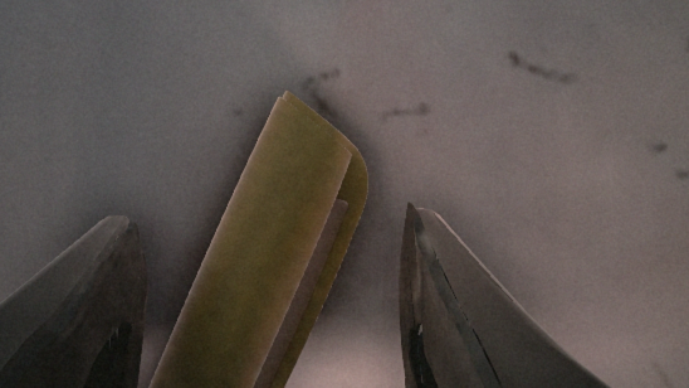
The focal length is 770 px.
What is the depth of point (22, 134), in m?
0.109
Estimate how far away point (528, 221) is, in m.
0.111
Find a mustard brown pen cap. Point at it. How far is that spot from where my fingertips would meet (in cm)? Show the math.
Where the fingertips would meet: at (276, 261), depth ≈ 10.1 cm
Mustard brown pen cap: at (259, 282), depth ≈ 9.9 cm
Forward = object depth - fingertip depth = 9.9 - 10.1 = -0.2 cm
Right of the fingertips ≈ -0.2 cm
Down from the fingertips ≈ 0.2 cm
Straight-line distance = √(forward² + right² + down²) = √((-0.2)² + (-0.2)² + 0.2²) = 0.3 cm
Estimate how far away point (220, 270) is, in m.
0.100
